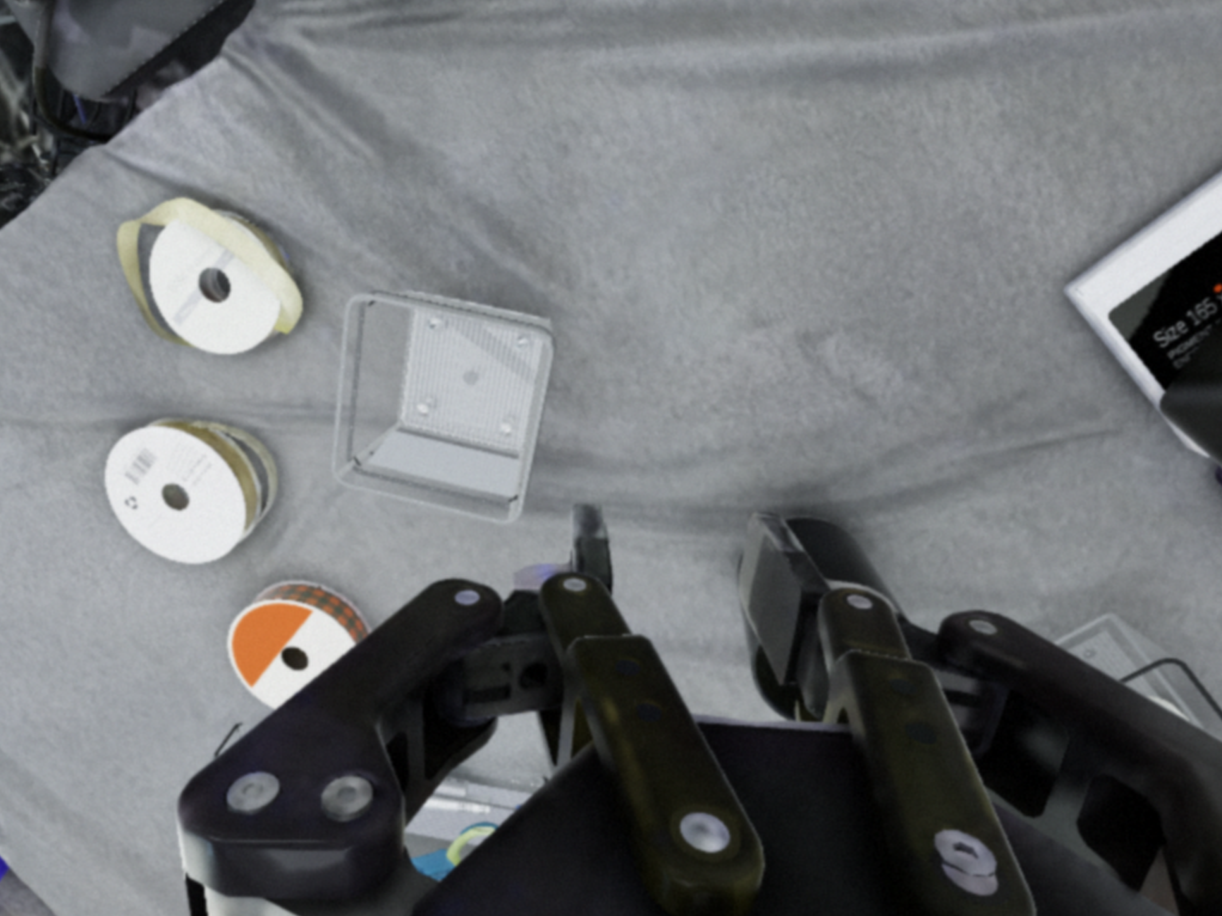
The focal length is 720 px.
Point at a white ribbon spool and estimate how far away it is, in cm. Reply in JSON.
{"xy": [272, 289], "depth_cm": 41.9}
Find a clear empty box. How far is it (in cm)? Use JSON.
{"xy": [413, 392], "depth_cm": 42.5}
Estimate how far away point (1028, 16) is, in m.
0.340
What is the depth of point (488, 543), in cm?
48.6
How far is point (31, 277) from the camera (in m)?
0.463
